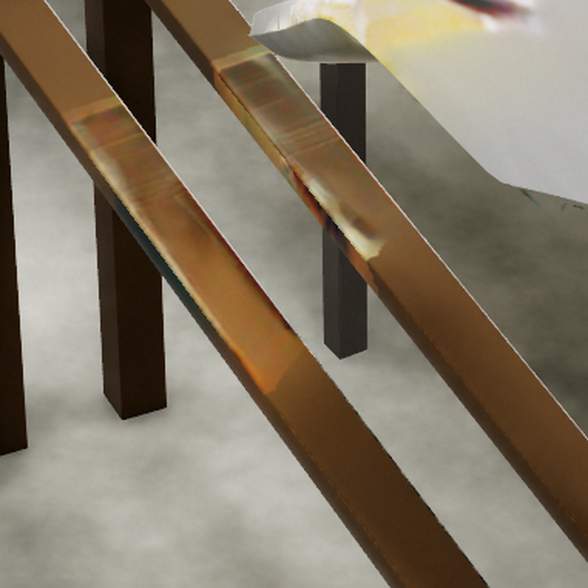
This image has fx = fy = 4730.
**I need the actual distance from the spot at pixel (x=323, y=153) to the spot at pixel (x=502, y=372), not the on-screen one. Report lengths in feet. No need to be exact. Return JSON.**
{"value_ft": 1}

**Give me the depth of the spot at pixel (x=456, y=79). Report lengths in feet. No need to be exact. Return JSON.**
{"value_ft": 10}

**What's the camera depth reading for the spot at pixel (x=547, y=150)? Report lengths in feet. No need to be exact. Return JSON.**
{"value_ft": 10}

